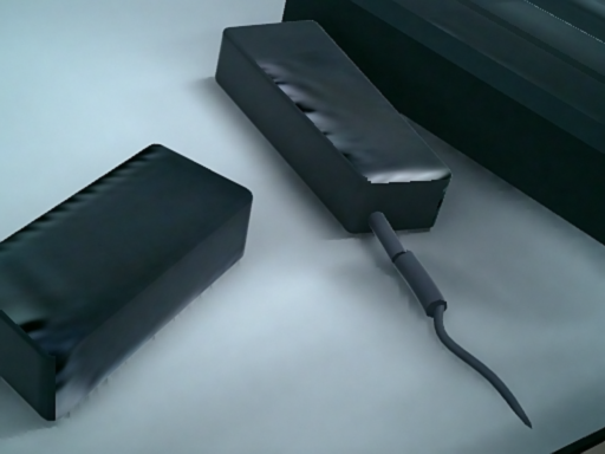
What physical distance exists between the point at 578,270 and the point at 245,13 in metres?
0.227

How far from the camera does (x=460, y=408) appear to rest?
37.6 cm

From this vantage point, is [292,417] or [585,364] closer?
[292,417]

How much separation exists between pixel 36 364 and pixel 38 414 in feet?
0.068

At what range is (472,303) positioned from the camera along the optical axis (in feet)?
1.390

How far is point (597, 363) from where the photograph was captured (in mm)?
410

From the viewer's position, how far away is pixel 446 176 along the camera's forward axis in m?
0.439

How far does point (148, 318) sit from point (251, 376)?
0.039 metres

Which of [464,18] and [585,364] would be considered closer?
[585,364]

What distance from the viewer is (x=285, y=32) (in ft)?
1.665

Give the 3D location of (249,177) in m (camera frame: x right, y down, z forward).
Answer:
(-0.022, -0.020, 0.459)

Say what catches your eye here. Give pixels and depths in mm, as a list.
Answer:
- small adapter (144,216): 373 mm

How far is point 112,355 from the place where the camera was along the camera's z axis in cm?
34.7

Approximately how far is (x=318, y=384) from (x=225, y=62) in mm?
186

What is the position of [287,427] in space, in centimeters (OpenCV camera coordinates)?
(-0.5, 6.3, 35.3)

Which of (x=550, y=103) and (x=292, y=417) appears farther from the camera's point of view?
(x=550, y=103)

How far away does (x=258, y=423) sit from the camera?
1.152 feet

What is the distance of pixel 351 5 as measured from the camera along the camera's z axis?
0.527 meters
